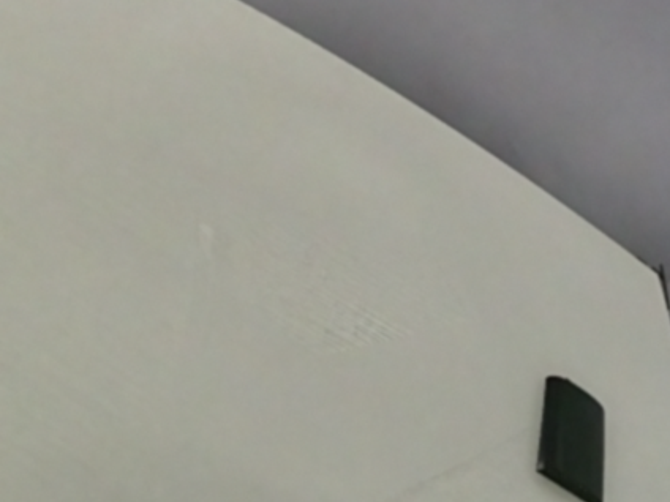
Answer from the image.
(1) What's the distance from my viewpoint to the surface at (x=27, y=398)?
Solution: 17.1 centimetres
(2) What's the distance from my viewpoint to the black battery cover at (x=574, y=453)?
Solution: 26.3 centimetres
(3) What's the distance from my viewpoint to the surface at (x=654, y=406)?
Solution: 34.3 centimetres
